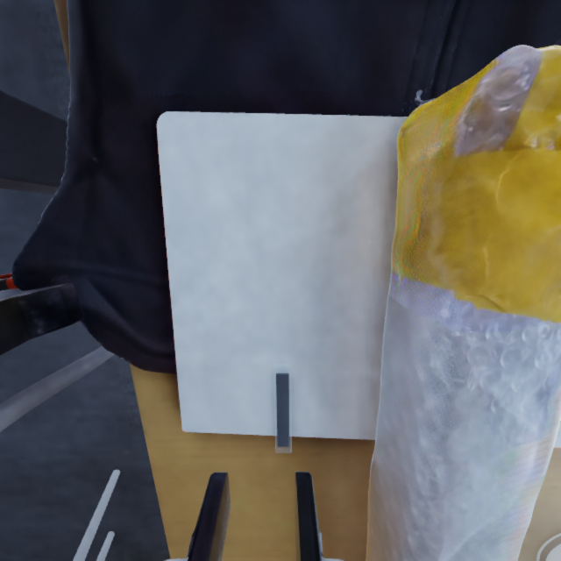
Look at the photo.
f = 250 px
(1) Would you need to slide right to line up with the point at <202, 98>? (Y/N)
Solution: N.
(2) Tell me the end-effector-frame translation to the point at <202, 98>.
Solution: In gripper coordinates, the offset from the fingertips to the point at <202, 98> is 1.2 inches to the left, 6.8 inches up and 2.3 inches forward.
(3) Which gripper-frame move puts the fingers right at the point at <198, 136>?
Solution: I'd say 1.4 inches to the left, 6.1 inches up and 2.2 inches forward.
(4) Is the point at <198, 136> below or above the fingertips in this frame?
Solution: The point at <198, 136> appears above the fingertips in the frame.
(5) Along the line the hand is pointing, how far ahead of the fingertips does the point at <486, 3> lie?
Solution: Approximately 2.4 inches.
